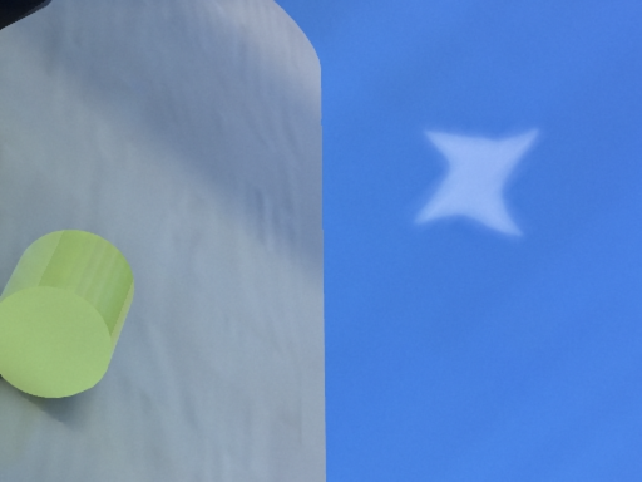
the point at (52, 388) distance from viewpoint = 49.6 cm
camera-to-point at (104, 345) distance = 49.1 cm
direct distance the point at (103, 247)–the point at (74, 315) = 2.7 cm
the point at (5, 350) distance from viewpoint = 49.3 cm
